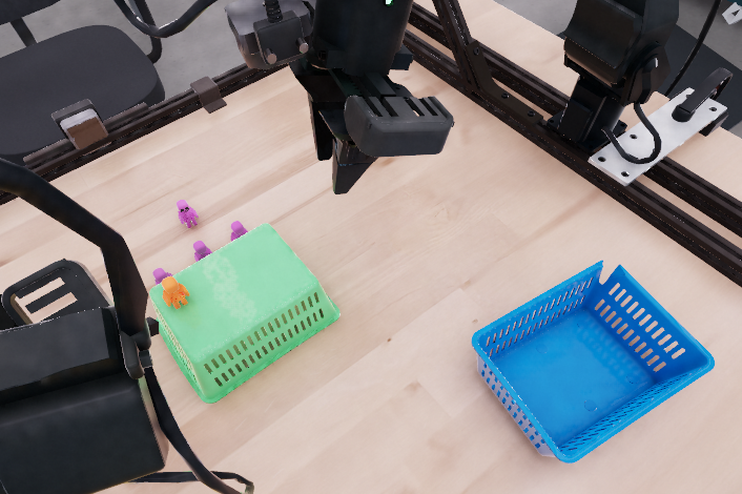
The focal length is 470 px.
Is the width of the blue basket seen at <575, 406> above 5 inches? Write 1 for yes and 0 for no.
1
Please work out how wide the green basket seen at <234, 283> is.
6.1 inches
